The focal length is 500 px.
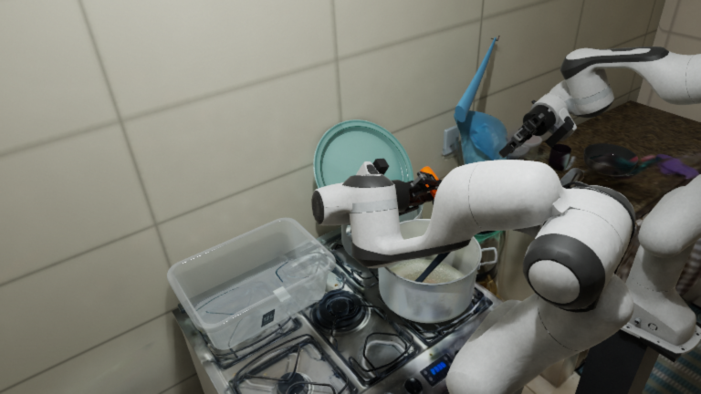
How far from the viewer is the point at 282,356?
4.278 feet

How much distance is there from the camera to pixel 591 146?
2161 millimetres

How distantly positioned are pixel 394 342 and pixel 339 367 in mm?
183

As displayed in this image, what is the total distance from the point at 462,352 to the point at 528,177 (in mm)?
375

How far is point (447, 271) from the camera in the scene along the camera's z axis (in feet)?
4.810

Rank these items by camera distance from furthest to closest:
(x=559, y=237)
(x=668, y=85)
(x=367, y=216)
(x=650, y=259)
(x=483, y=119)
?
(x=483, y=119) > (x=650, y=259) > (x=668, y=85) > (x=367, y=216) > (x=559, y=237)

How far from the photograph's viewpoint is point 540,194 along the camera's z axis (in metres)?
0.685

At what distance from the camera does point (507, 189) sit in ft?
2.308

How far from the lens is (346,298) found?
1443mm

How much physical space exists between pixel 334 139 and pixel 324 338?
59.7 centimetres

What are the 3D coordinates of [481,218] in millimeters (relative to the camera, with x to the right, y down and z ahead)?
(196, 32, 743)

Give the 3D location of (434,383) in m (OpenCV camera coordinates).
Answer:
(0.207, 0.458, 1.218)

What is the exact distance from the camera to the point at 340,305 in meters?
1.399

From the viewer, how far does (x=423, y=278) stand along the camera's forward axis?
1.356m

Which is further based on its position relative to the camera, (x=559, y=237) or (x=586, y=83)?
(x=586, y=83)

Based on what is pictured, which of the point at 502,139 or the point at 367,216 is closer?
the point at 367,216

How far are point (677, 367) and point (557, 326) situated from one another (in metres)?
2.006

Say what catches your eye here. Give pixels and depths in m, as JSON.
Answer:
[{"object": "clear plastic box", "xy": [280, 244], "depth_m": 1.536}, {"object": "blue plastic bag", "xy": [481, 135], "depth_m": 1.729}, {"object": "maroon mug", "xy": [562, 153], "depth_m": 2.038}, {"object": "dark bowl", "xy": [601, 156], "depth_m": 2.165}]
